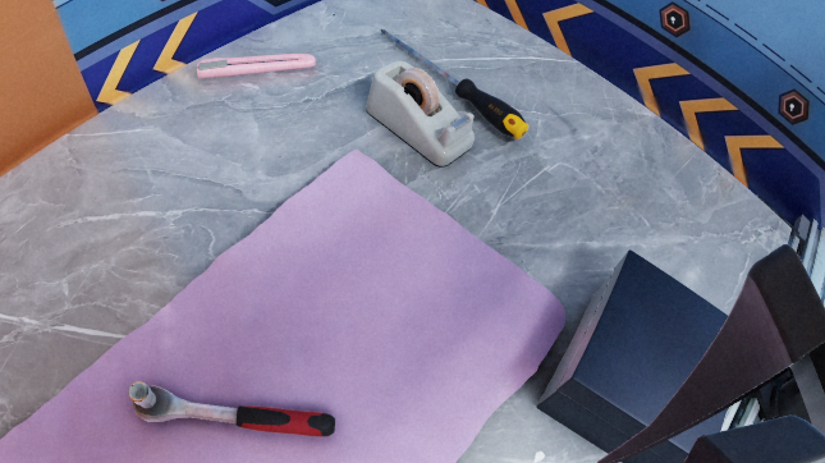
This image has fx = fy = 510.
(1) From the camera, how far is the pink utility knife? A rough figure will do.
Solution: ~0.58 m.
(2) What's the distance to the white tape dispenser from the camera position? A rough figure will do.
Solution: ~0.48 m.
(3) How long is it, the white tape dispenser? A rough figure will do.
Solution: ~0.12 m.
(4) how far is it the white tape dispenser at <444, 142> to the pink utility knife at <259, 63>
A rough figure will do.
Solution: ~0.25 m.
